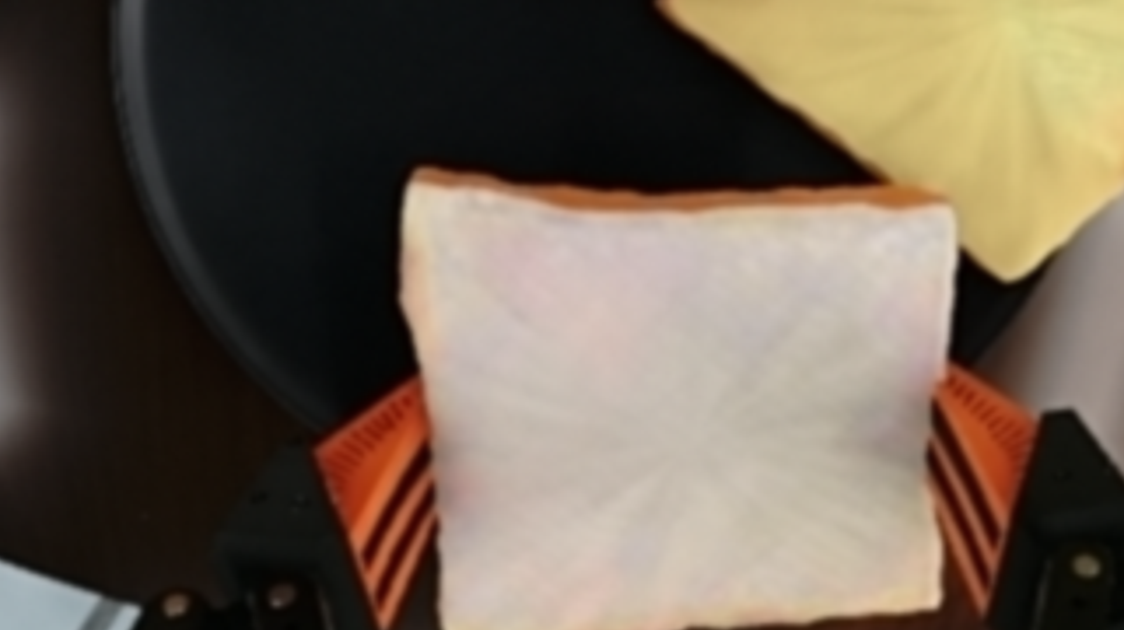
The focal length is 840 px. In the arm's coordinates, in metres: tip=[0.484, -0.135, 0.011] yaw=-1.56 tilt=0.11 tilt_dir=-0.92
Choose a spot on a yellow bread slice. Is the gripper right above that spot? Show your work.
Yellow bread slice: pixel (1097, 22)
Spot straight below the gripper: (670, 346)
Error right in the picture ≈ 0.104 m
Error up in the picture ≈ 0.085 m
Picture right, in the arm's axes = (cos(yaw), sin(yaw)) = (cos(-1.56), sin(-1.56)) = (0.011, -1.000)
Picture up, in the arm's axes = (-sin(yaw), cos(yaw)) = (1.000, 0.011)
Move = error right * picture right + error up * picture up = 0.104 * (0.011, -1.000) + 0.085 * (1.000, 0.011) = (0.086, -0.103) m
New position = tip + move = (0.484, -0.135) + (0.086, -0.103) = (0.570, -0.238) m
Length of the move = sqrt(0.086^2 + (-0.103)^2) = 0.134 m
Lined up (within 0.02 m)? 0.134 >= 0.02, so no
